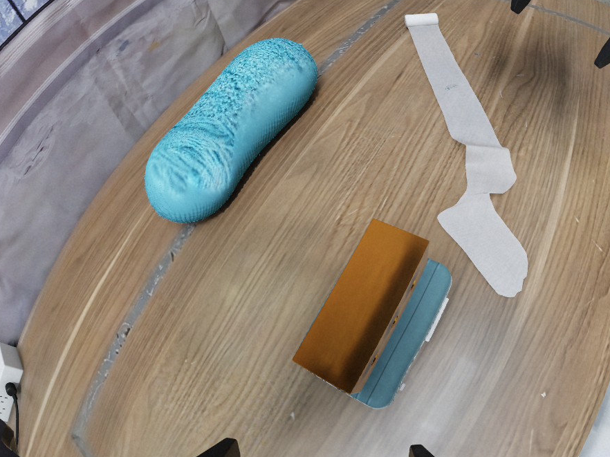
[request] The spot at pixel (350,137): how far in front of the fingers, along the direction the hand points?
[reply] ~27.4 centimeters.
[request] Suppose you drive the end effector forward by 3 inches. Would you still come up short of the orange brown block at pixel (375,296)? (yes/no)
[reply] Yes.
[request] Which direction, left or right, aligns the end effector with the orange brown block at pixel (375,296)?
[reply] Right.
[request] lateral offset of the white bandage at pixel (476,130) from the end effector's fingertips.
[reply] Right: 15.2 centimeters.
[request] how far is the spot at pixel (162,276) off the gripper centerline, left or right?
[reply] Left: 20.8 centimeters.
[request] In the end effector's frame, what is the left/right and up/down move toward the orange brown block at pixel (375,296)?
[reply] Right: 2.5 centimeters, up: 3.9 centimeters.
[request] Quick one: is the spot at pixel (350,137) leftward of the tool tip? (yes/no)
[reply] No.
